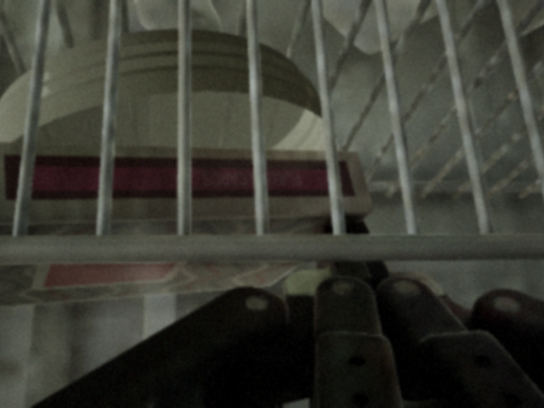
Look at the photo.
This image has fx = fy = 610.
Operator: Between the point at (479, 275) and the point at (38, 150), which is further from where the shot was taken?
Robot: The point at (479, 275)
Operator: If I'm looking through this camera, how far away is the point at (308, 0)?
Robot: 5.2 in
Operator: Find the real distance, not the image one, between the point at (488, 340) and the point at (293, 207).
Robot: 2.3 in
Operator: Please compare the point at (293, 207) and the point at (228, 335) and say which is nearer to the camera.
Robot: The point at (228, 335)
